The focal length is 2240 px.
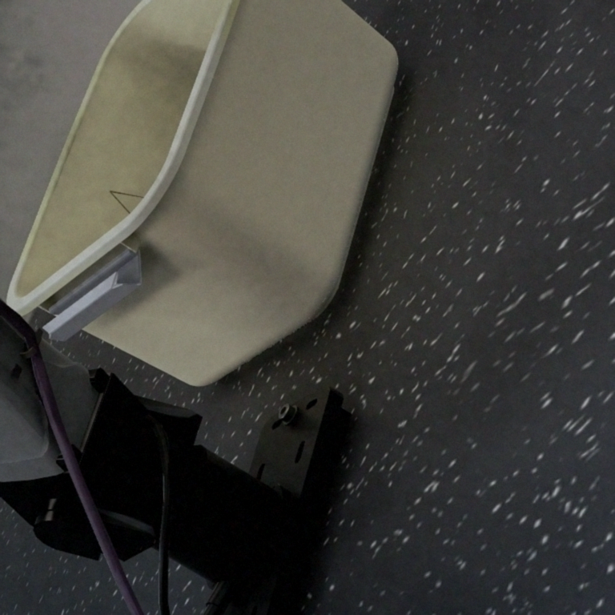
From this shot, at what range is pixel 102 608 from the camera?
4.735ft

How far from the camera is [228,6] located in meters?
1.390

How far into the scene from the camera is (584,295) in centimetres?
113.8

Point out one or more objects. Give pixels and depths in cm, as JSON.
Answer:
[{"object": "cream bin", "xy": [277, 105], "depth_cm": 140.2}]

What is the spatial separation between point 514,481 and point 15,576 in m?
0.610

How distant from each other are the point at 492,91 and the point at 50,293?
0.300 m

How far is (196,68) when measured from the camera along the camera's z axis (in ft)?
5.216

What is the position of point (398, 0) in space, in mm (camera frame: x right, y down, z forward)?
(65, -219, 1598)

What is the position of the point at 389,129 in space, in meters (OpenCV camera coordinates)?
(0.054, -0.118, 1.479)

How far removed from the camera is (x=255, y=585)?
1.224 meters

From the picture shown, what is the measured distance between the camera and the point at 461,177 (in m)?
1.342

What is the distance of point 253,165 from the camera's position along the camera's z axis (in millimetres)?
1370

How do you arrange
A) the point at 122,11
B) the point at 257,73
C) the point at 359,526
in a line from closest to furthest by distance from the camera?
the point at 359,526 < the point at 257,73 < the point at 122,11

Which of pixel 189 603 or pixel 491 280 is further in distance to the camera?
pixel 189 603

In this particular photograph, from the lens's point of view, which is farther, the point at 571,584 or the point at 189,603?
the point at 189,603

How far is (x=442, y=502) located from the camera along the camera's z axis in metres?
1.144

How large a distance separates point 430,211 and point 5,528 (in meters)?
0.501

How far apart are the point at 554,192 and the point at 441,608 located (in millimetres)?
262
